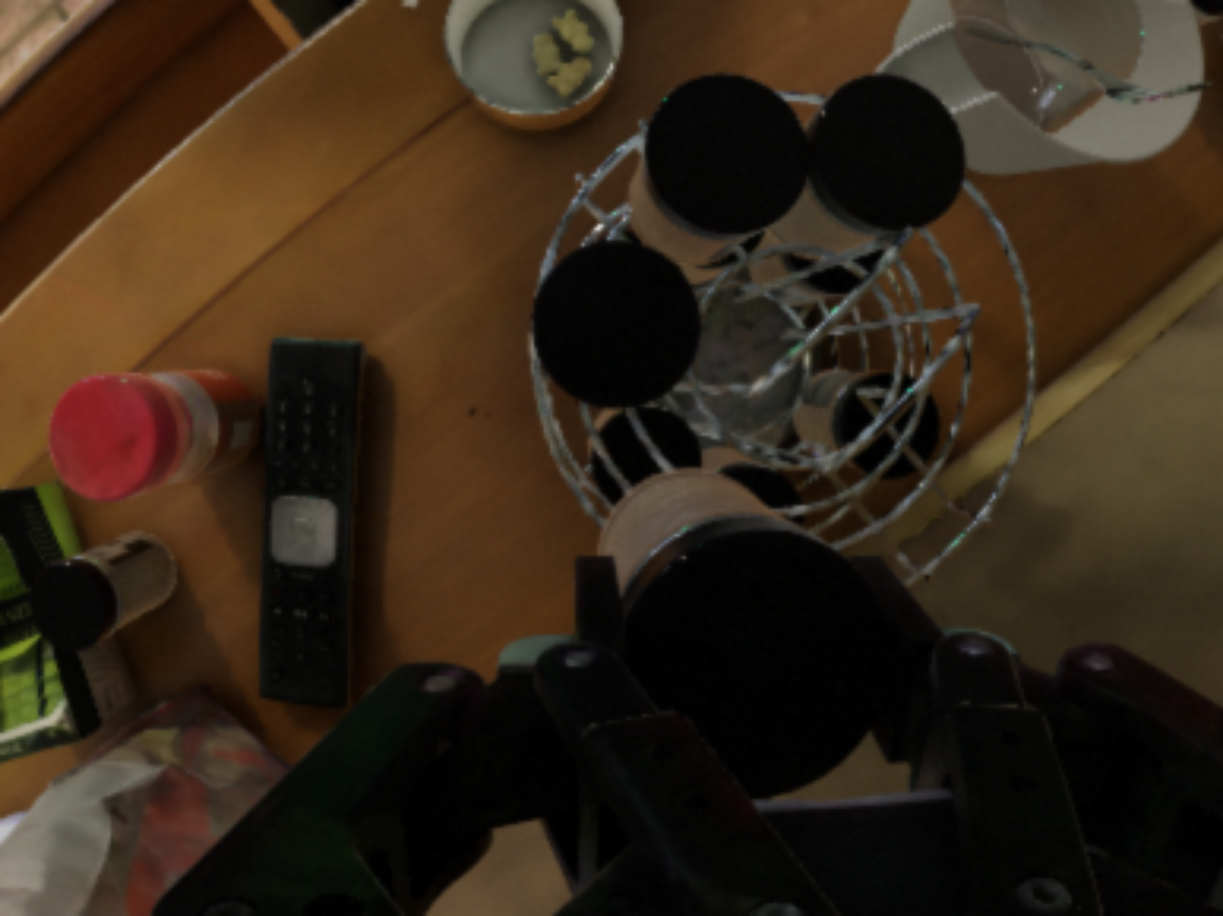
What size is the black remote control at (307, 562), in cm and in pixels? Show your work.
Real size ≈ 18.9 cm
Edge pixels: (301, 703), (317, 341)
Size in pixels = sqrt((317 - 301)^2 + (703 - 341)^2) = 362 px
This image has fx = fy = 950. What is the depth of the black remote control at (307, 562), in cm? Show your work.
Distance = focal length * real size / size in pixels = 950 * 18.9 / 362 = 49.6 cm
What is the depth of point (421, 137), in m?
0.462
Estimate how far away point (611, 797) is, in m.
0.096
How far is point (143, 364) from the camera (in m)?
0.493
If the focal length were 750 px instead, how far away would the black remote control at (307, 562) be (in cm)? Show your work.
Distance = focal length * real size / size in pixels = 750 * 18.9 / 362 = 39.2 cm
